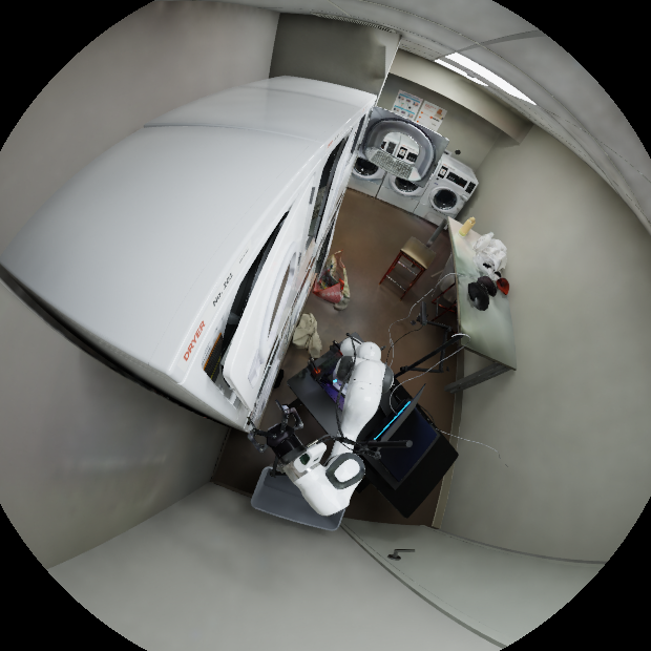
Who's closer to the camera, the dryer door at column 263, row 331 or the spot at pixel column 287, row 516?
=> Going with the dryer door at column 263, row 331.
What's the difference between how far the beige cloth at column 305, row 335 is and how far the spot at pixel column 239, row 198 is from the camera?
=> About 76.9 in further away.
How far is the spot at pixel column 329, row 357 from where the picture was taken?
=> About 64.0 in from the camera.
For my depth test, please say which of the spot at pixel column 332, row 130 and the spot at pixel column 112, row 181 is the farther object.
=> The spot at pixel column 332, row 130 is the farther one.
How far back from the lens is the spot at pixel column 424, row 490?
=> Around 52.4 in.
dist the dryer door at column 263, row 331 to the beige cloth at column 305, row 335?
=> I get 71.4 in.
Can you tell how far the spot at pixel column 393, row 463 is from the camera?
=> It's about 50.1 in away.
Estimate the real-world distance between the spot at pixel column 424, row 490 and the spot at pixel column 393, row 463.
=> approx 15.6 in
